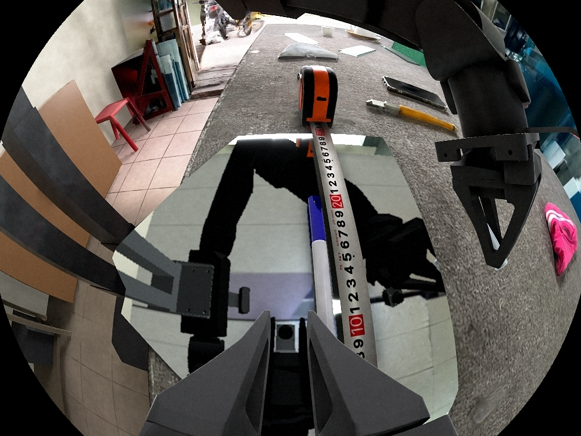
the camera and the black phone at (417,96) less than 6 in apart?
No
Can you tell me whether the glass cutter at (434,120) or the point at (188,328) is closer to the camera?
point at (188,328)
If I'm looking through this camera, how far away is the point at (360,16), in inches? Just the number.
4.4
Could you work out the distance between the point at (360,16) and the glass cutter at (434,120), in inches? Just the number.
9.2
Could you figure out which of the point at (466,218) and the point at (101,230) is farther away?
point at (101,230)
